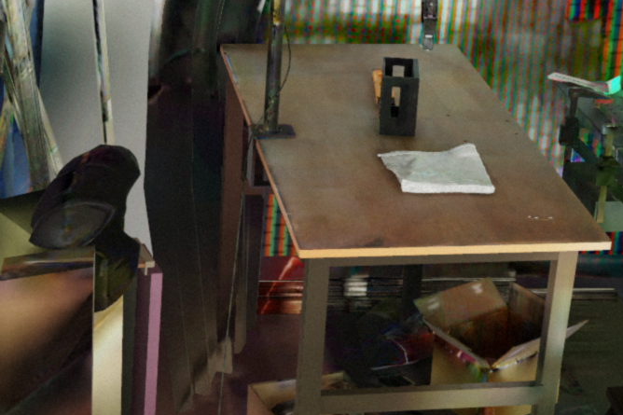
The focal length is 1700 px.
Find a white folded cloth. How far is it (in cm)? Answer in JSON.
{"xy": [438, 167], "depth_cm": 346.8}
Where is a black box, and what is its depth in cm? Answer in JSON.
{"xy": [398, 123], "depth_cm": 364.7}
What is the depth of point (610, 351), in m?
4.64
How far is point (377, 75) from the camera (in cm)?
397.3
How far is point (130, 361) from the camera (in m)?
3.58
